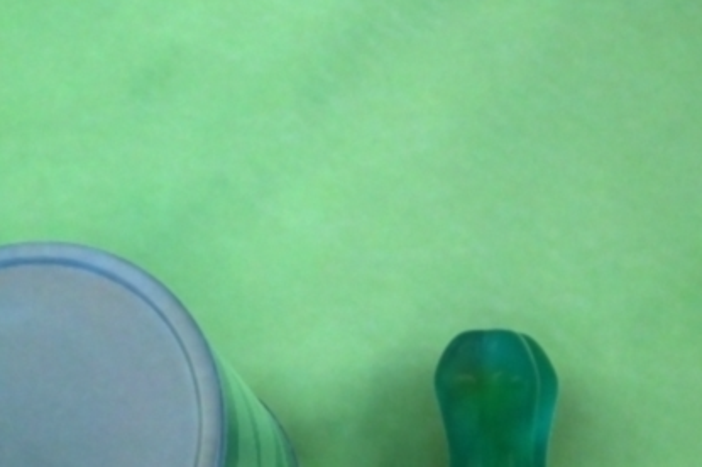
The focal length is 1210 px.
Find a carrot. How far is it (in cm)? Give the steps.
Pixel: (476, 369)
Edge pixels: (436, 397), (558, 397)
Apparent size = 558 - 436 = 122 px
Physical size: about 1.7 cm
Depth = focal length * physical size / apparent size = 1210 * 1.7 / 122 = 16.9 cm
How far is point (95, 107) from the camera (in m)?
0.21
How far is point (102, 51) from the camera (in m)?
0.21
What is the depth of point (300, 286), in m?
0.20
